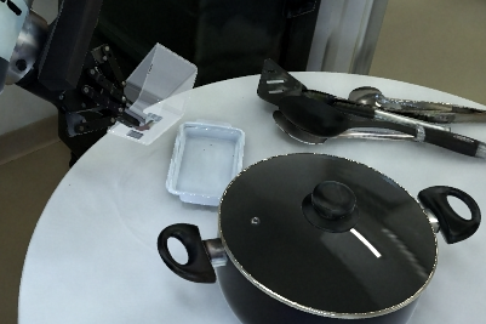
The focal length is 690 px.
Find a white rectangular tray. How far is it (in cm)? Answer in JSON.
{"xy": [194, 169], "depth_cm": 98.8}
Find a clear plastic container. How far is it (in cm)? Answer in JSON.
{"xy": [154, 81], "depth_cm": 83.4}
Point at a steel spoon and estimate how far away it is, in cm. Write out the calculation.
Position in the image: (359, 91)
Endpoints: (350, 92), (450, 110)
Span in the image = √((450 - 350)² + (110 - 92)²) = 102 px
Actual span ≈ 16.2 cm
Depth = focal length × actual span / span in the image = 690 × 16.2 / 102 = 109.6 cm
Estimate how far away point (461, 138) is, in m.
1.041
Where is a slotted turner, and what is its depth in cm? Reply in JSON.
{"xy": [289, 80], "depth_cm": 111.4}
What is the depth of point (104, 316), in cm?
78.9
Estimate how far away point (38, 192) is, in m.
1.971
